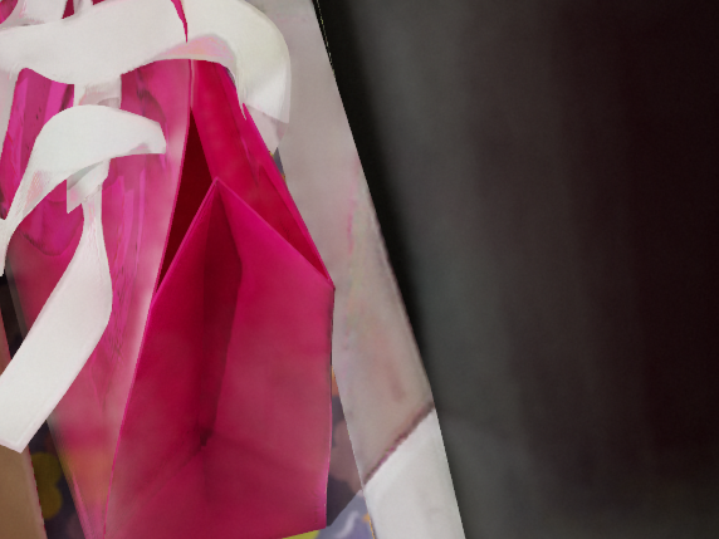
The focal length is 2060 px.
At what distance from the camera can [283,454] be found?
575 mm

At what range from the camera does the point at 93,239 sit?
0.496 metres

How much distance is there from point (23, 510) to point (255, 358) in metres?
0.107

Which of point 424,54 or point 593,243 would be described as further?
point 424,54

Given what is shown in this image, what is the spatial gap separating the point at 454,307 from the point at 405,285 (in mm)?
40

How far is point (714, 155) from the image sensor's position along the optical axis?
0.470m

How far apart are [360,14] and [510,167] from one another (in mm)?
127

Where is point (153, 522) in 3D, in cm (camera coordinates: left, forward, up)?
(5.9, 59.2, -7.3)

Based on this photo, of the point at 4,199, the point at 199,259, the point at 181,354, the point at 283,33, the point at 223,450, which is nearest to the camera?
the point at 199,259

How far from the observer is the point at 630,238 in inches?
20.11

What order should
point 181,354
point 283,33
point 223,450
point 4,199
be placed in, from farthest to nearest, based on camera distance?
1. point 283,33
2. point 4,199
3. point 223,450
4. point 181,354

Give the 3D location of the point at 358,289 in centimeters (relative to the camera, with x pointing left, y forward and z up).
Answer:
(0.0, 65.2, -0.6)

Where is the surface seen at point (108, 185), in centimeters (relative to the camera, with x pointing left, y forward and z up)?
(6.6, 54.2, 2.2)

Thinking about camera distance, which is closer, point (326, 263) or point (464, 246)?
point (464, 246)

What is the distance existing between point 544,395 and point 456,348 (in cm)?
6.1

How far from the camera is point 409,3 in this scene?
0.640 metres

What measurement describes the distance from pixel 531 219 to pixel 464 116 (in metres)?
0.053

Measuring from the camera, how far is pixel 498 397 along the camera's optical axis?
1.942 ft

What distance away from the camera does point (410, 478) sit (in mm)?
627

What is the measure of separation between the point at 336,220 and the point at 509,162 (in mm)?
100

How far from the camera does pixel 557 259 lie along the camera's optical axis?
55.0cm

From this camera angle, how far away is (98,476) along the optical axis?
562 mm

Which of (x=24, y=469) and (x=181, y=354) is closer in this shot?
(x=181, y=354)
